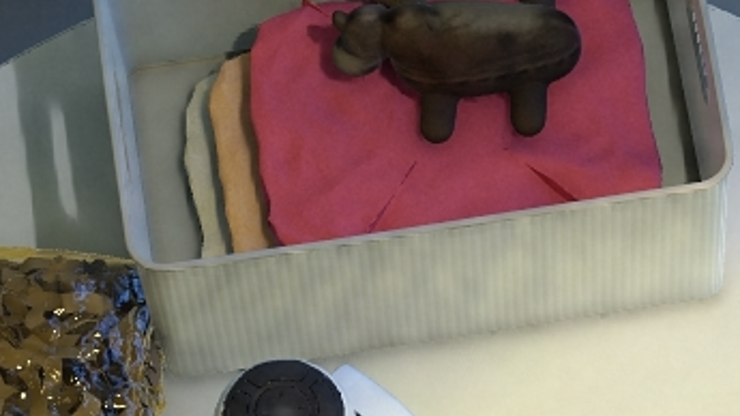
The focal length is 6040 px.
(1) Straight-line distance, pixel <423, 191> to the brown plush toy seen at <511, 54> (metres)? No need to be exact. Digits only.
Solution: 0.1
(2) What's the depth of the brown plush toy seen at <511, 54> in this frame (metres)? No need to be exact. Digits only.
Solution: 3.8
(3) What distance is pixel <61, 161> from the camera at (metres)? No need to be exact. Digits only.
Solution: 4.0
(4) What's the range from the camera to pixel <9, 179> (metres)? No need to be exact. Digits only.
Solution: 4.0
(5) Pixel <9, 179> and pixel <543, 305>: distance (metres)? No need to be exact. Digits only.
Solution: 0.4
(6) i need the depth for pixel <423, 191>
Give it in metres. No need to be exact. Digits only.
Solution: 3.8
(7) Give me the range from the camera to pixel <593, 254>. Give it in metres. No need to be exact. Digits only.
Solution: 3.8
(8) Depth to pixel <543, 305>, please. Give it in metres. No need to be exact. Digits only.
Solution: 3.9
